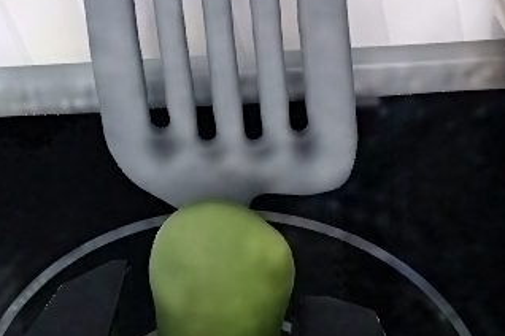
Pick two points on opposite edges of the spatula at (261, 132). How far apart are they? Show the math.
Real size ≈ 3.3 cm
Edge pixels: (106, 142), (357, 127)
Apparent size = √((357 - 106)² + (142 - 127)²) = 251 px
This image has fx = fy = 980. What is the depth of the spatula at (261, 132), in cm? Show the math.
Depth = focal length · real size / apparent size = 980 · 3.3 / 251 = 12.9 cm
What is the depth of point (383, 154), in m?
0.181
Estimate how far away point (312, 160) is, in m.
0.129
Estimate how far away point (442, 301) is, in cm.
19.1
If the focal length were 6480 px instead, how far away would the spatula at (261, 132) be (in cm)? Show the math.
Depth = focal length · real size / apparent size = 6480 · 3.3 / 251 = 85.2 cm
